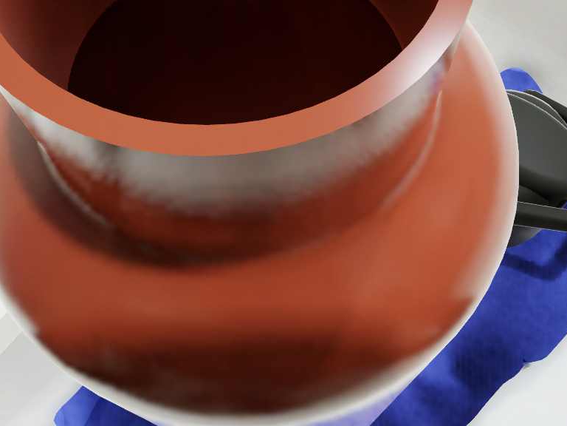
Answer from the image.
How much distance separates the camera from the spot at pixel x=148, y=5 in m? Answer in a sentence.
The camera is 0.104 meters from the spot at pixel x=148, y=5.
Is distance camera to the spot at pixel x=120, y=232 smaller than 0.09 meters?
yes
What's the z-distance of the spot at pixel x=86, y=396 from the camera in m? Tell me briefly.
Looks like 0.217 meters.
What's the depth of the spot at pixel x=469, y=341 in this frame in m? Answer in a sentence.
It's 0.226 meters away.
Find the depth of the spot at pixel x=139, y=299. Answer in m. Tell me briefly.
Depth: 0.066 meters.
